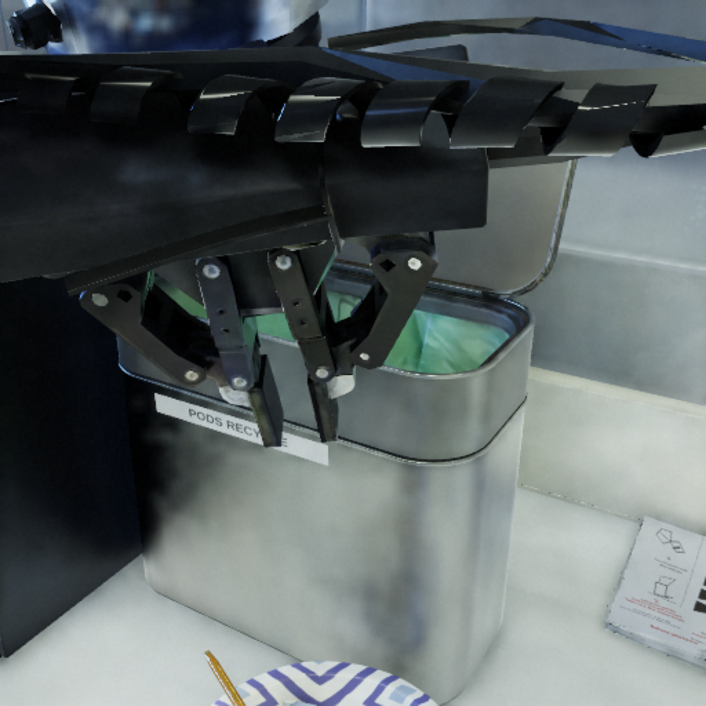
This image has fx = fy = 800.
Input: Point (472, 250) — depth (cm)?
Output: 46.7
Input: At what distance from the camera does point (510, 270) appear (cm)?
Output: 45.6
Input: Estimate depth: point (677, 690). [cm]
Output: 47.1
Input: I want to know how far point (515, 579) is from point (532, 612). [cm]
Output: 3.3
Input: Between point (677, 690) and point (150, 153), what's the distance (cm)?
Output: 45.1
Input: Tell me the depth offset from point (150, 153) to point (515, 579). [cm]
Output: 38.4
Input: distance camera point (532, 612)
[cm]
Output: 52.8
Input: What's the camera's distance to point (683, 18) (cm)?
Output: 49.9
